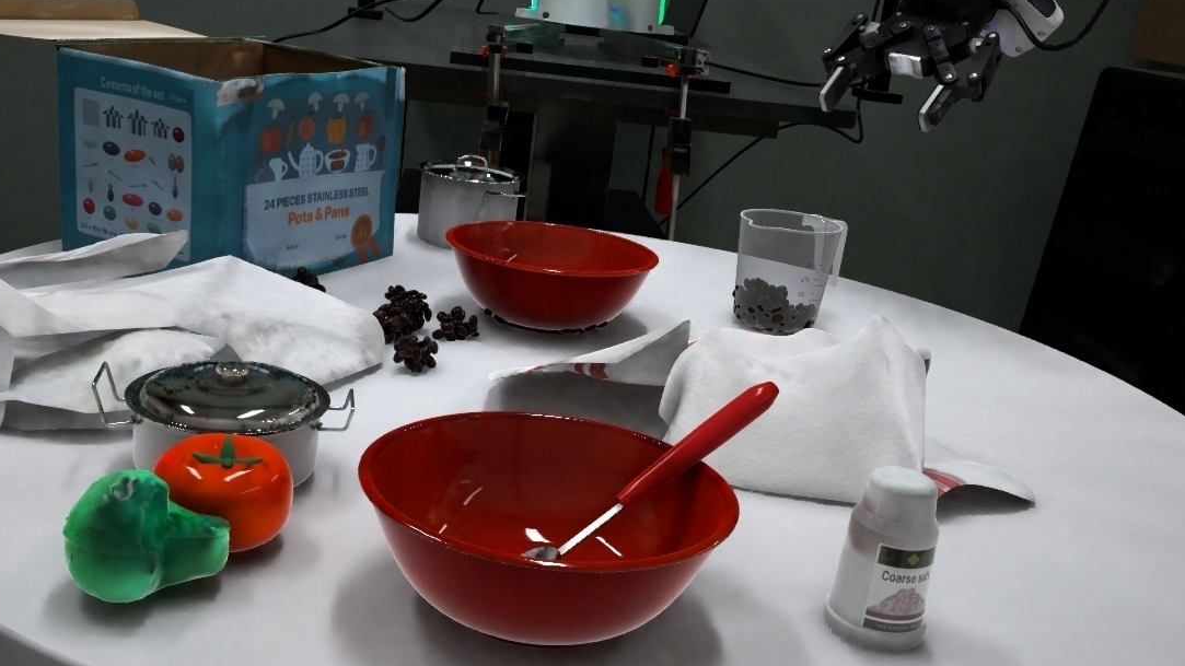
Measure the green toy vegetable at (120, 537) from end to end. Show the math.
Actual span ~ 5.4 cm
Endpoints: (64, 556), (197, 512)
Span in the image = sqrt((197 - 64)**2 + (556 - 512)**2) = 140 px
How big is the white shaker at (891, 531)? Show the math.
Actual span ~ 7.9 cm
Endpoints: (869, 646), (904, 468)
Span in the image = sqrt((904 - 869)**2 + (646 - 468)**2) = 181 px
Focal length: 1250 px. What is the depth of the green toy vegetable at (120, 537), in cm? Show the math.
Distance = focal length * actual span / span in the image = 1250 * 5.4 / 140 = 48.2 cm
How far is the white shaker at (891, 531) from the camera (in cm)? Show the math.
Distance = focal length * actual span / span in the image = 1250 * 7.9 / 181 = 54.6 cm
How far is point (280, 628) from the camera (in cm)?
50.1
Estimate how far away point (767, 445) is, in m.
0.696
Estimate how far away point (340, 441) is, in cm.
68.9
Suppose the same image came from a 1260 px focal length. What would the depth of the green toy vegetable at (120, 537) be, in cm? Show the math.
Distance = focal length * actual span / span in the image = 1260 * 5.4 / 140 = 48.6 cm
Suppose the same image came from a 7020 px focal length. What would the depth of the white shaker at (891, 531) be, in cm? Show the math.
Distance = focal length * actual span / span in the image = 7020 * 7.9 / 181 = 306.4 cm
